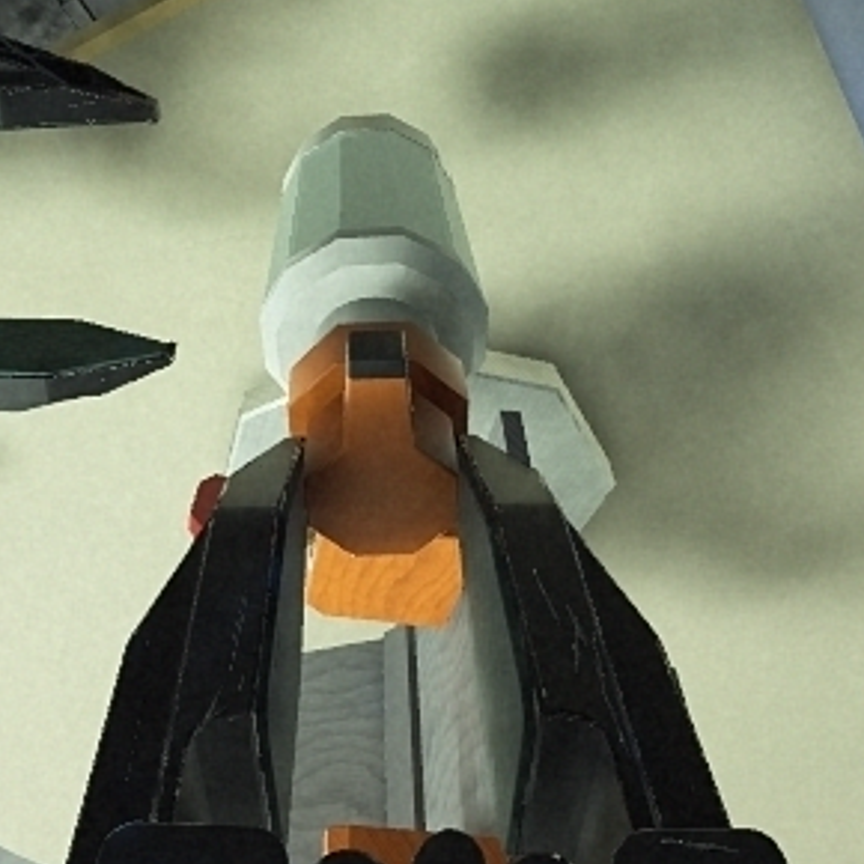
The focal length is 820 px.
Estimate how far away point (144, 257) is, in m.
0.287
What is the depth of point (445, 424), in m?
0.116
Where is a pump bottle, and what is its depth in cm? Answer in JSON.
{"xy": [385, 415], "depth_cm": 10.3}
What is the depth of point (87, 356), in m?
0.202
